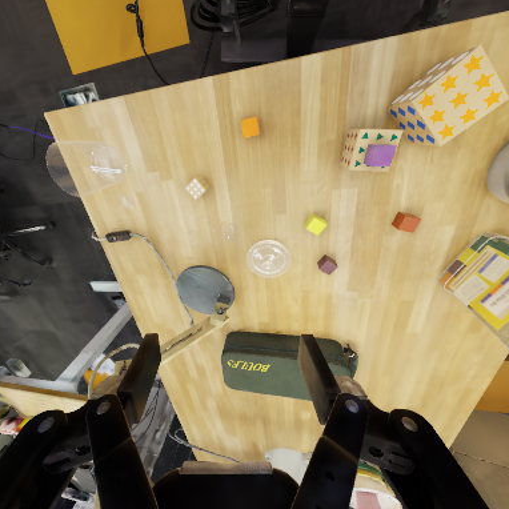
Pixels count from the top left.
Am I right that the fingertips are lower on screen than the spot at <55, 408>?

no

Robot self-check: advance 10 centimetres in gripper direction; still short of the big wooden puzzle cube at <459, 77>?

yes

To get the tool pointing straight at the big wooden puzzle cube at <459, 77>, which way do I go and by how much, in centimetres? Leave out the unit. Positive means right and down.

(25.5, -19.9)

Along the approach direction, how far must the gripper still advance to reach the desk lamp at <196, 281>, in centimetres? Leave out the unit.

34.6

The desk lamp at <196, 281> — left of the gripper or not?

yes

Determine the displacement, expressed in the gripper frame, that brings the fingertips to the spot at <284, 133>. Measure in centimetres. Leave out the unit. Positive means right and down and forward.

(8.9, -15.8, 27.8)

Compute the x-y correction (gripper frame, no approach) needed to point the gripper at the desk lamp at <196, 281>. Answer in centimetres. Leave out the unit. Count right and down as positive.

(-8.4, 15.6)

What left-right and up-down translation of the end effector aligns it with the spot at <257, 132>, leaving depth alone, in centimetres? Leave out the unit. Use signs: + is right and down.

(4.2, -15.7)

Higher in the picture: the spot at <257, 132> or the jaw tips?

the spot at <257, 132>

